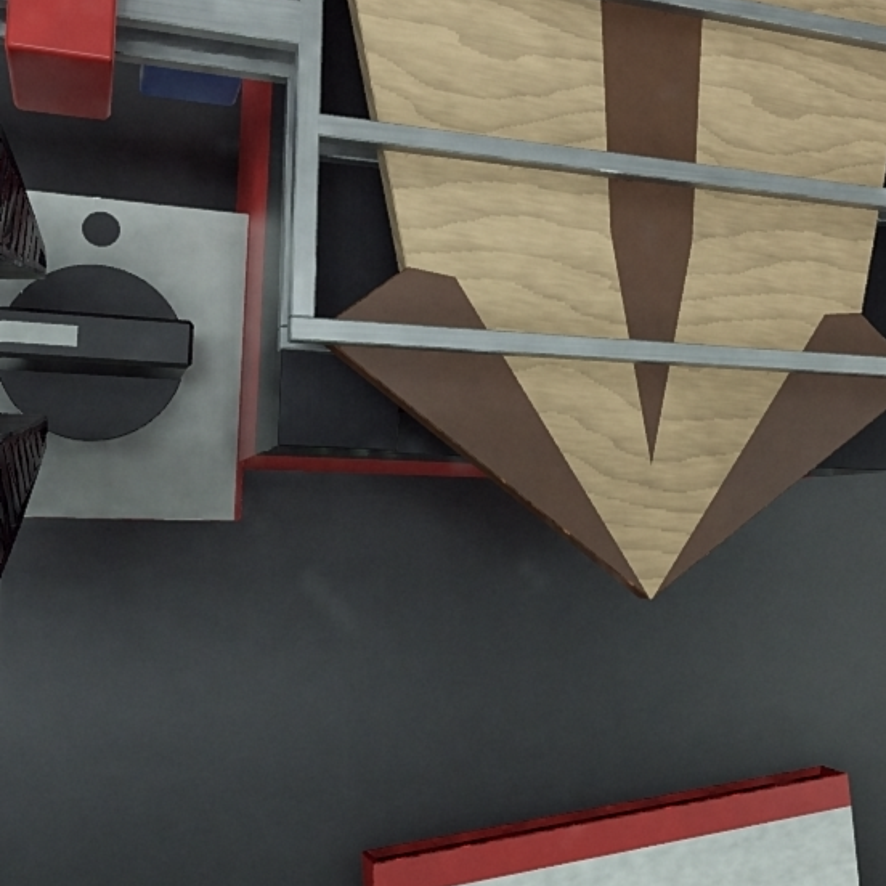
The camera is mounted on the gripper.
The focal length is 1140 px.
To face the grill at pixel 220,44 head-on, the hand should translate 3.3 centimeters to the right and 5.4 centimeters up.
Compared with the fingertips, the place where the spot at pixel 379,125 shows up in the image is higher.
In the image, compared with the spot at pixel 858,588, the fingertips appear higher.
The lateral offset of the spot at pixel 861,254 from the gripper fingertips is 15.6 centimeters to the right.
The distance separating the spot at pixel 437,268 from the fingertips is 7.3 centimeters.
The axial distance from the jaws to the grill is 0.9 centimeters.
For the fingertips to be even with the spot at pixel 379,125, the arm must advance 0.7 centimeters.
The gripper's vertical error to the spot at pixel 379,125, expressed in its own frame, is 3.9 centimeters up.
